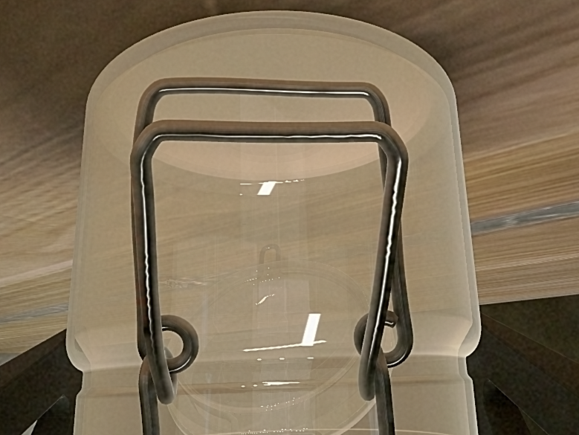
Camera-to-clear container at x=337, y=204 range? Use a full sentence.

Seen from the camera, the clear container at x=337, y=204 lies at a depth of 7.7 cm.

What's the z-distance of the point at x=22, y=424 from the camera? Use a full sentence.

The photo places the point at x=22, y=424 at a depth of 8.5 cm.

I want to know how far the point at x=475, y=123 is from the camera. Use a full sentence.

The distance between the camera and the point at x=475, y=123 comes out to 13.0 cm.

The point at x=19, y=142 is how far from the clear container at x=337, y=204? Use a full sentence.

The 3D distance between the clear container at x=337, y=204 and the point at x=19, y=142 comes to 9.2 cm.

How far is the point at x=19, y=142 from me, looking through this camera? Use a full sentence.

In camera coordinates, the point at x=19, y=142 has a depth of 13.1 cm.

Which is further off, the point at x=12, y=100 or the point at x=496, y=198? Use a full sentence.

Between the point at x=496, y=198 and the point at x=12, y=100, the one that lies farther from the camera is the point at x=496, y=198.

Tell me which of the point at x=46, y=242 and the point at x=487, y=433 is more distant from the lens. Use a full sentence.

Ranking the point at x=46, y=242 and the point at x=487, y=433 by depth, the farther comes out as the point at x=46, y=242.

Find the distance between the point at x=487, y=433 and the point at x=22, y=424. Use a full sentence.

A straight line from the point at x=487, y=433 to the point at x=22, y=424 would be 8.2 cm long.

